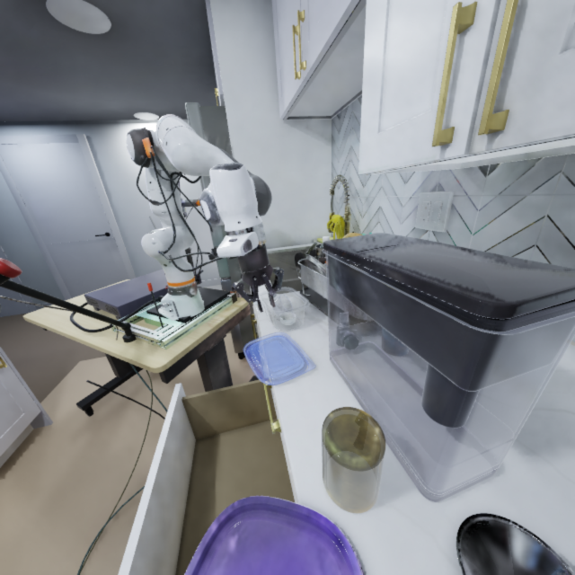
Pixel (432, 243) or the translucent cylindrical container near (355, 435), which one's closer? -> translucent cylindrical container near (355, 435)
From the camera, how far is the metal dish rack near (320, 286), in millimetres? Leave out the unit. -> 627
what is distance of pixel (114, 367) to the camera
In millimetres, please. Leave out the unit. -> 1573
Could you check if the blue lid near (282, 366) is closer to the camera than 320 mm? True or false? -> false
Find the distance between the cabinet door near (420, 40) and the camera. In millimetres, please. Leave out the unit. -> 363
